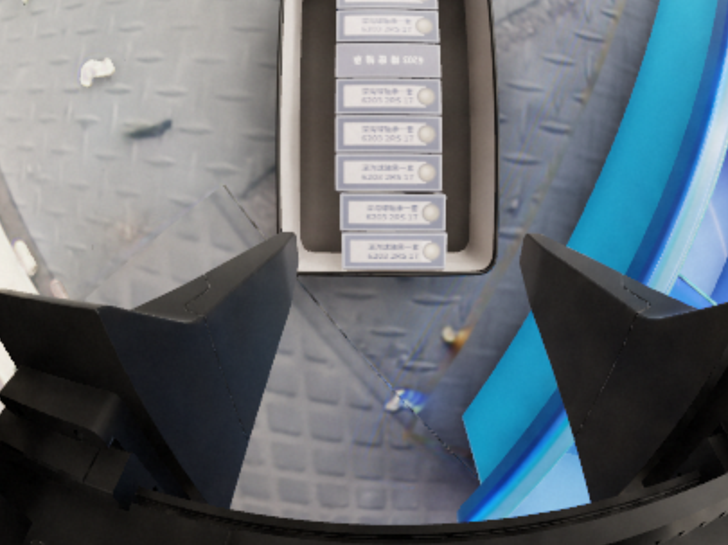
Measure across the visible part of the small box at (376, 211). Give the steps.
Actual size ≈ 4.5 cm
Endpoints: (339, 211), (445, 211)
Size in pixels = 445 - 339 = 106 px
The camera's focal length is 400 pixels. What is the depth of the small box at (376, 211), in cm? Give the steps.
Depth = focal length · actual size / size in pixels = 400 · 4.5 / 106 = 17.0 cm
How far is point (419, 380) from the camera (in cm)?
22.6
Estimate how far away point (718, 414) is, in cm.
3.7
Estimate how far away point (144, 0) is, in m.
0.205
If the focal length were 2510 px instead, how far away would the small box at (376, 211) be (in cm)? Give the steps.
Depth = focal length · actual size / size in pixels = 2510 · 4.5 / 106 = 106.6 cm
